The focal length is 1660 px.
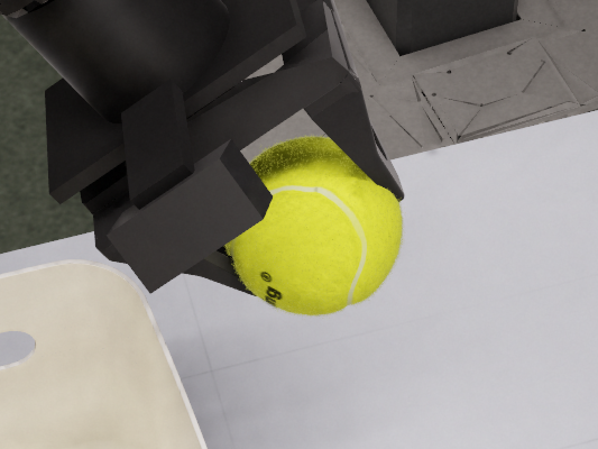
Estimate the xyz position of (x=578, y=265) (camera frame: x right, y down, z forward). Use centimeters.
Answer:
(14.6, 2.1, 86.8)

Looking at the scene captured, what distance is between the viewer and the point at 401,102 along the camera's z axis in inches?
57.69

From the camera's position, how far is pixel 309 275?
0.590m

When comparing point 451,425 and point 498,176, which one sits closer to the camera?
point 451,425

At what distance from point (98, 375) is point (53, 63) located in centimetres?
23.8

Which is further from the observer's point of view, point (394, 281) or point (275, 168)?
point (394, 281)

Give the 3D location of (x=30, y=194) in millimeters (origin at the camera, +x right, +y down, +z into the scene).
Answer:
(-278, -31, 1723)

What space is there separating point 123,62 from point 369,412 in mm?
328

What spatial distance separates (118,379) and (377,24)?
32.87 inches

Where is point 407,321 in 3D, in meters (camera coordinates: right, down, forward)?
(0.056, 0.050, 0.849)

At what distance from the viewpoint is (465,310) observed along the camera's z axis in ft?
2.796

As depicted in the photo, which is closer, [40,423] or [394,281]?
[40,423]

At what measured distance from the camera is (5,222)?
5.579ft

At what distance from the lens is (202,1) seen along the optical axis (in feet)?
1.795

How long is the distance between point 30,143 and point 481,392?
1031 mm

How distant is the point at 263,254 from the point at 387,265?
4.7 cm

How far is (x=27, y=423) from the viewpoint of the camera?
764 millimetres

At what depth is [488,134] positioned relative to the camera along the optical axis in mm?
1441

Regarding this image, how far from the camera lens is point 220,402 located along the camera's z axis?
0.821 m

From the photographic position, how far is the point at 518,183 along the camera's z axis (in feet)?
2.964

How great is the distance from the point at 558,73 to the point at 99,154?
0.983 m

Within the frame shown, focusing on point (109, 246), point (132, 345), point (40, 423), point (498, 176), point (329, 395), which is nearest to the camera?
point (109, 246)

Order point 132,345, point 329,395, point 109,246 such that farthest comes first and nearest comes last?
point 329,395 → point 132,345 → point 109,246
